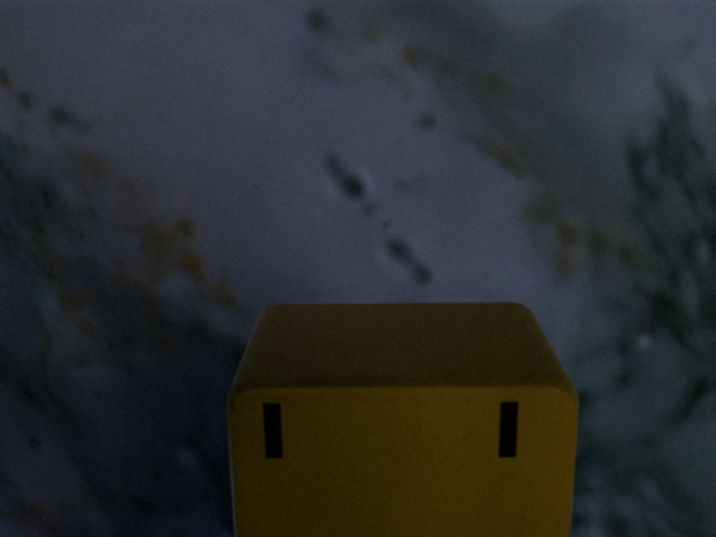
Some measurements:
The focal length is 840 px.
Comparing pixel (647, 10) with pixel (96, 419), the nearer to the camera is pixel (647, 10).
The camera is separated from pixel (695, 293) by 146mm.
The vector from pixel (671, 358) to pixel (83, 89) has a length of 110mm.
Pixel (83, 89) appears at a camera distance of 135mm.
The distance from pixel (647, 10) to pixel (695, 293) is 49mm.
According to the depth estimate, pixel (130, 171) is 139mm from the camera.
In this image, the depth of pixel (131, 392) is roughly 151mm.
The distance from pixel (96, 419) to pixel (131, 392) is 9mm.
